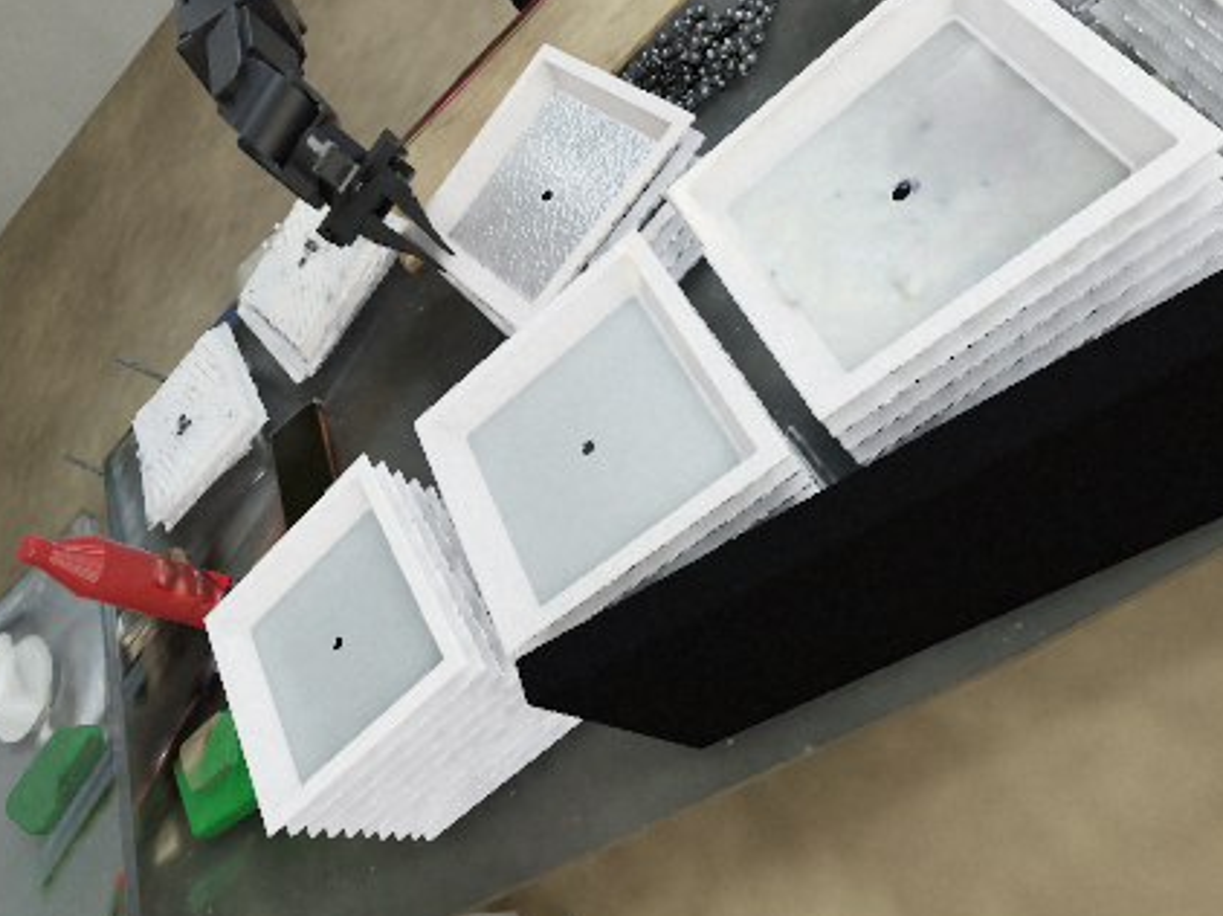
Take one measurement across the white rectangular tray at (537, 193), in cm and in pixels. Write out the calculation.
Real size ≈ 19.9 cm
Edge pixels: (468, 286), (622, 81)
Size in the image = √((622 − 468)² + (286 − 81)²) = 256 px
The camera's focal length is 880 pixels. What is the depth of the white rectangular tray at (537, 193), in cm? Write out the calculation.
Distance = focal length × real size / size in the image = 880 × 19.9 / 256 = 68.4 cm
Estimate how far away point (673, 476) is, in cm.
52.2
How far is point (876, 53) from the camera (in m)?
0.51
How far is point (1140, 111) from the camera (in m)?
0.40
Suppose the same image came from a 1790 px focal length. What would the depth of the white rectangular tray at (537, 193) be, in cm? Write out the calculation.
Distance = focal length × real size / size in the image = 1790 × 19.9 / 256 = 139.1 cm
